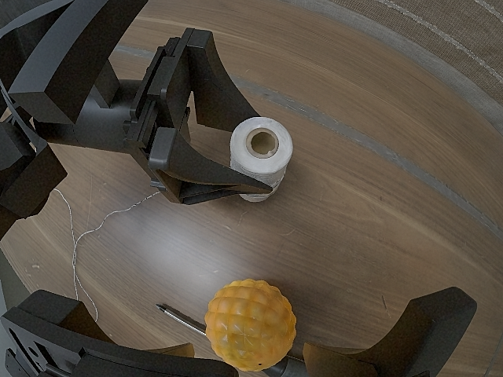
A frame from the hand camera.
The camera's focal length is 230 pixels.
Operator: How far ahead of the fingertips, along the gripper's axis, is the yellow ball (inches)?
Robot: Approx. 1.4 inches
Operator: gripper to the yellow ball: go left or go right?
Robot: Right
Operator: What is the current distance between the fingertips and the white spool (inches)?
Robot: Approx. 6.4 inches
Operator: How far is pixel (x=222, y=116) displaced sideways from the gripper fingers (inches)?
Robot: 0.8 inches left
Operator: depth of pixel (x=419, y=151)
Answer in inches.
Robot: Approx. 11.9 inches
Operator: How far must I push the gripper forward so the fingertips line up with pixel (x=244, y=36) (inches)?
Robot: Approx. 11.8 inches
Operator: Can you confirm pixel (x=419, y=151) lies to the right of the end effector?
Robot: Yes
